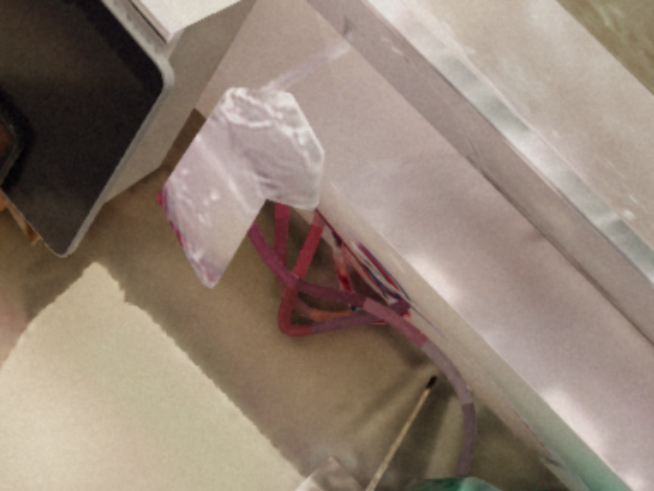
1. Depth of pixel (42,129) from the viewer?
30.3 inches.
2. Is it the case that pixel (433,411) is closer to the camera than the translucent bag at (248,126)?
Nope.
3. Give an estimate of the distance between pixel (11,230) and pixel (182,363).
5.8 inches.
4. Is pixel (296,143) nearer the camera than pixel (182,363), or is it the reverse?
Pixel (296,143).
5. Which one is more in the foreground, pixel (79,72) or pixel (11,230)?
Pixel (79,72).
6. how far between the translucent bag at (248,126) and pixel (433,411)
10.4 inches.
